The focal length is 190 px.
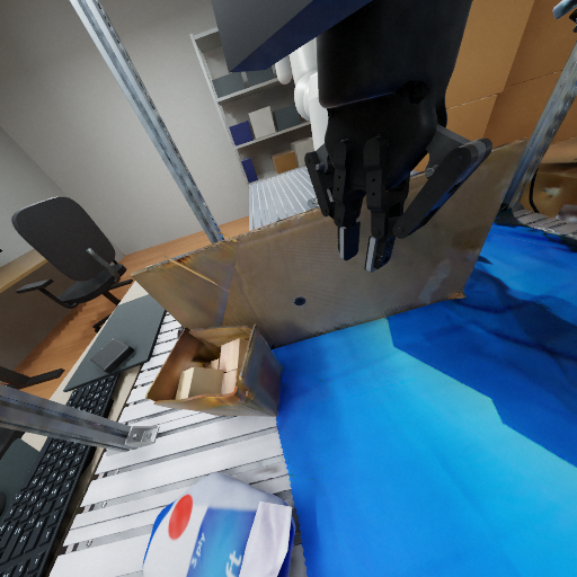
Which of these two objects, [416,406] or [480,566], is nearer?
[480,566]

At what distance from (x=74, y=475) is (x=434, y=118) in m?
0.693

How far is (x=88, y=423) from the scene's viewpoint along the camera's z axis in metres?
0.313

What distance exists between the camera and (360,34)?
88 millimetres

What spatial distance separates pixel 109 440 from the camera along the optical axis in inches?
12.91

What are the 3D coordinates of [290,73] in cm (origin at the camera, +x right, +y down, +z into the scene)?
(0.8, -105.6, 94.1)

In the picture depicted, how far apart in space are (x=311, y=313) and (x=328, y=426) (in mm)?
194

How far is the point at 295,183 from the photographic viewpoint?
1.224 m

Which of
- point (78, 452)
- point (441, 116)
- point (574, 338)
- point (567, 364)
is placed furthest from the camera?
point (78, 452)

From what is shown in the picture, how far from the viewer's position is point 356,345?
40.6cm

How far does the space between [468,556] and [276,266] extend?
0.401 meters

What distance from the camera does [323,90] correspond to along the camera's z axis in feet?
0.369

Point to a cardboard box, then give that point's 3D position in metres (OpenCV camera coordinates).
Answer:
(165,385), at (-0.182, 0.144, 0.282)

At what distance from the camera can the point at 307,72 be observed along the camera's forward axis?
608 millimetres

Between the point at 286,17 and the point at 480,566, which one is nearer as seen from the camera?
the point at 286,17

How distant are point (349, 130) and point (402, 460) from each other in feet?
1.296

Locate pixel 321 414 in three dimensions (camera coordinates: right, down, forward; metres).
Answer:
(0.058, 0.218, 0.332)

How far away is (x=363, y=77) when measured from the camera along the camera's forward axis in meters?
0.095
